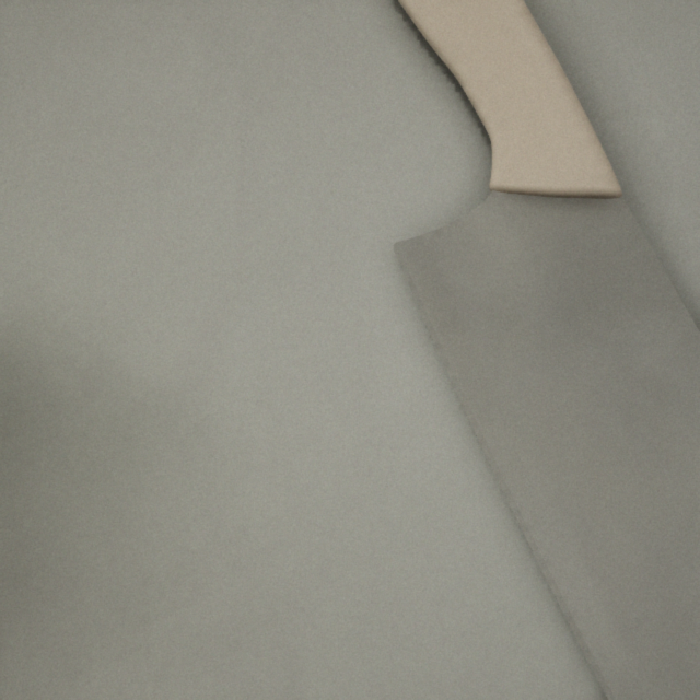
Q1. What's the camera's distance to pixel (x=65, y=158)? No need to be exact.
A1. 35cm.

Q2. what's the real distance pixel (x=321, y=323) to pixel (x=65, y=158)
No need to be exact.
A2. 8cm.

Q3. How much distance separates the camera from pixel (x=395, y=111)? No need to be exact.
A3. 35cm.

